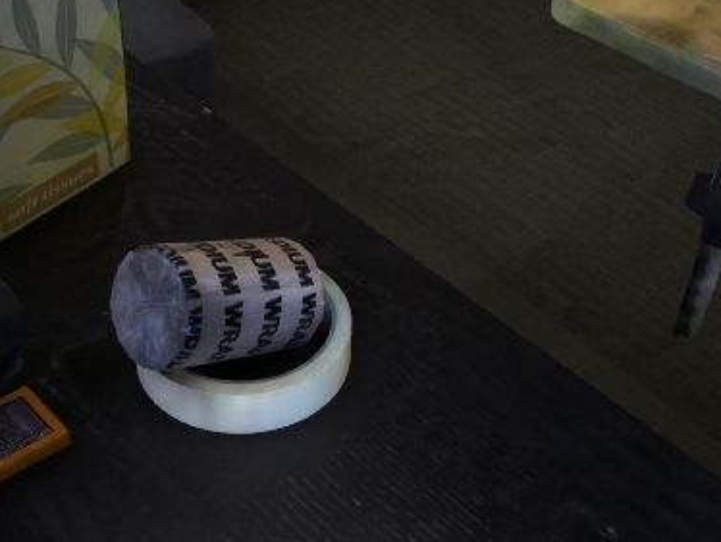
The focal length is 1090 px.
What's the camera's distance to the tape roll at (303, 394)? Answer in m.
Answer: roughly 0.46 m
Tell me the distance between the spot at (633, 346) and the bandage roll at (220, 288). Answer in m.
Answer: roughly 1.23 m
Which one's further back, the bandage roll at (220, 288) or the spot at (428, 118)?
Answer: the spot at (428, 118)
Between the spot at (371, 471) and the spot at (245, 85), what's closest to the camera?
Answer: the spot at (371, 471)
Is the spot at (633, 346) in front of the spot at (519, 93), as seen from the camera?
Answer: yep
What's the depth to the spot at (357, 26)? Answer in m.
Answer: roughly 2.29 m
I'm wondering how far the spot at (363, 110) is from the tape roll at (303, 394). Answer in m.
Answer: roughly 1.62 m
